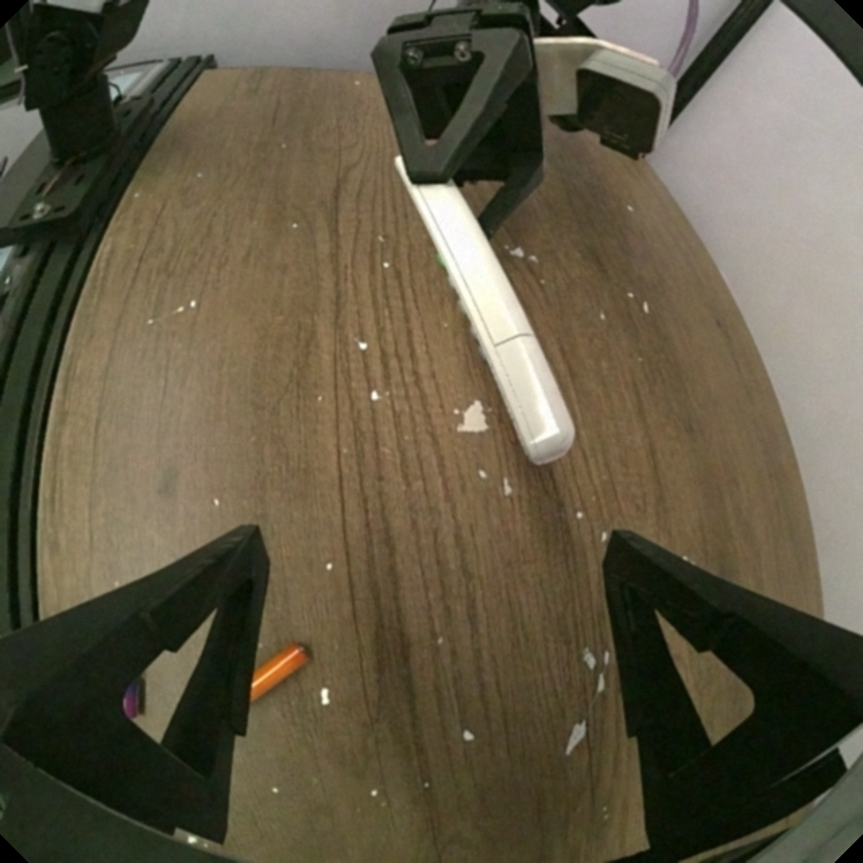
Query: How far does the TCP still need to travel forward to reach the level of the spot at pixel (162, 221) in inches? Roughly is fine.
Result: 8
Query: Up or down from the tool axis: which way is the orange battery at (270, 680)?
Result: down
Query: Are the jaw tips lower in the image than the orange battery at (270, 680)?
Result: no
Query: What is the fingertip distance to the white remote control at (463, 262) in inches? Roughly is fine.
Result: 4
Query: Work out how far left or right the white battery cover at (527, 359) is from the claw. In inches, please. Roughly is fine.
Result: right: 1
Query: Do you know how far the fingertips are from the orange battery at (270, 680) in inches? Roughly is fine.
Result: 5
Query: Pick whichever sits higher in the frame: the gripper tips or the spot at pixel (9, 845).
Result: the gripper tips
